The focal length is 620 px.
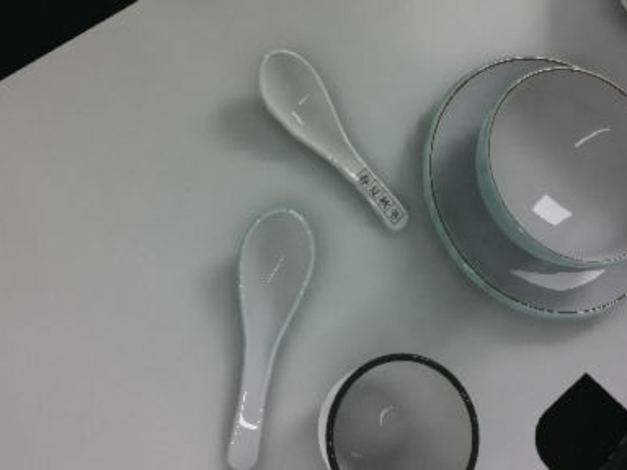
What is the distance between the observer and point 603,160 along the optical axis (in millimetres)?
415

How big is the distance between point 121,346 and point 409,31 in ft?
0.91

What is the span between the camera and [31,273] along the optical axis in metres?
0.34

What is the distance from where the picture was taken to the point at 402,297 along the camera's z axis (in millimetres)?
385

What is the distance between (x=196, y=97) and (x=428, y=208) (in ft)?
0.52

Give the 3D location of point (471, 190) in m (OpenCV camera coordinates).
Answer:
(0.103, -0.029, 0.404)

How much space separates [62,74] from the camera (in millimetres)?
372

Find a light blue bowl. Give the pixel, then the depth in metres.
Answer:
(595, 177), 0.415 metres

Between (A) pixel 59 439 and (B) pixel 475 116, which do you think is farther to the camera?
(B) pixel 475 116

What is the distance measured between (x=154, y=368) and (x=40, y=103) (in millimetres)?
166

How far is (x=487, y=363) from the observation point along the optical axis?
0.39m

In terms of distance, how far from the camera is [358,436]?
0.35 m

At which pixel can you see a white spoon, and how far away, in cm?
[302,85], 38.9 cm

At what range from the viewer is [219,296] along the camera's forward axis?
14.26 inches

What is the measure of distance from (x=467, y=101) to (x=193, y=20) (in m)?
0.18

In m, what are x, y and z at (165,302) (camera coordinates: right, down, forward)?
(-0.083, 0.038, 0.355)

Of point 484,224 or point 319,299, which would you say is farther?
point 484,224

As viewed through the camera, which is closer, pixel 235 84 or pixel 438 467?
pixel 438 467

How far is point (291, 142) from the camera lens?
392 millimetres

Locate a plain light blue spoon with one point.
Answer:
[268, 263]
